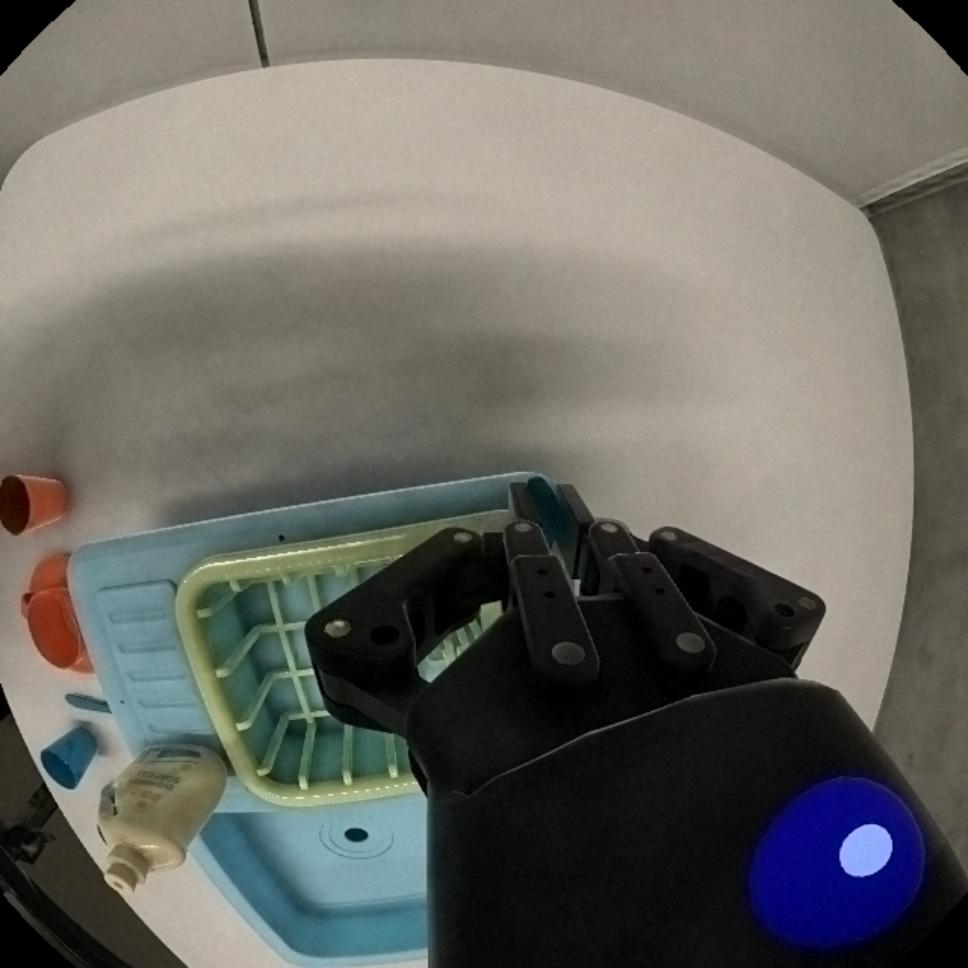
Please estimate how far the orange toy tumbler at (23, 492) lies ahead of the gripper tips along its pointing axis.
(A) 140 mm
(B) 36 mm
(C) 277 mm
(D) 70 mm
(B) 36 mm
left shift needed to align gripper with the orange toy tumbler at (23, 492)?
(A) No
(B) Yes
(B) Yes
